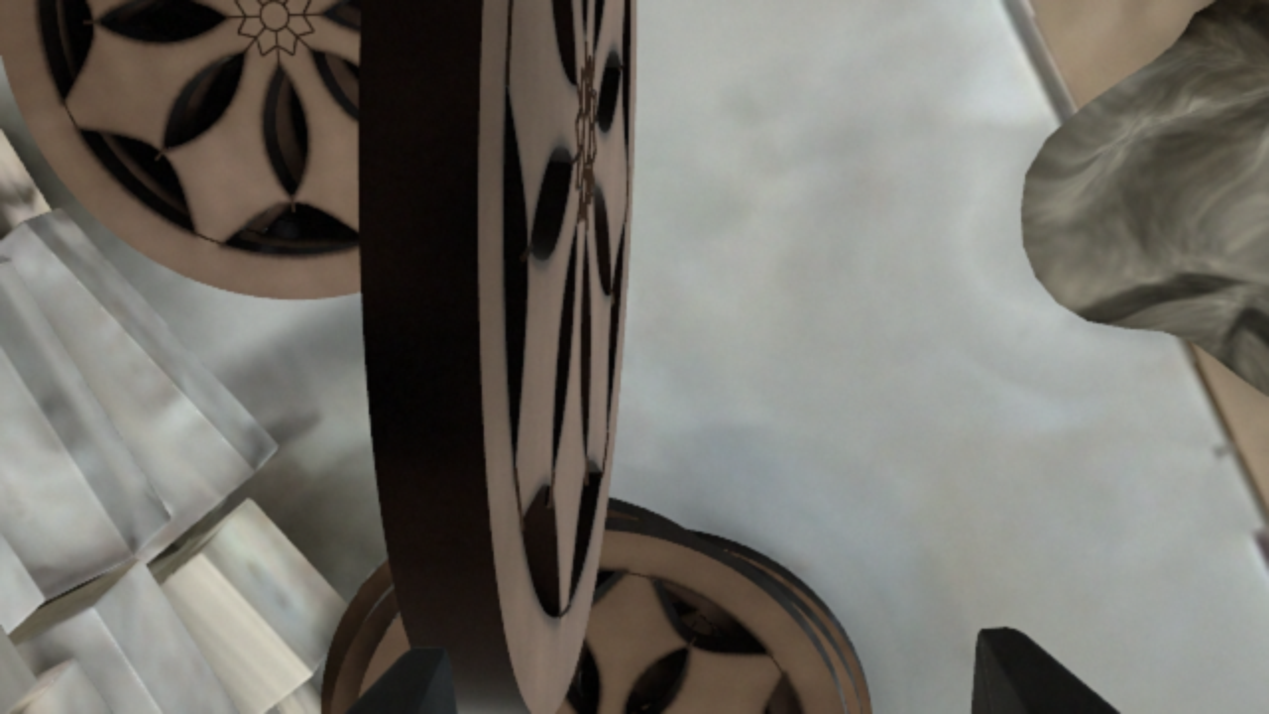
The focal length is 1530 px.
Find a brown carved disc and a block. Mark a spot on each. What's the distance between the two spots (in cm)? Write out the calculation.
Brown carved disc: pixel (72, 118), depth ~ 36.6 cm
Block: pixel (272, 649), depth ~ 41.7 cm
Difference across the image ~ 14.2 cm
Depth difference = 41.7 - 36.6 = 5.1 cm
Distance = sqrt(difference across the image**2 + depth difference**2) = sqrt(14.2**2 + 5.1**2) = 15.1 cm
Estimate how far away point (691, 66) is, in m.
0.436
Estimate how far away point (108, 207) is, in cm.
37.1
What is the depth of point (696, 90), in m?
0.437
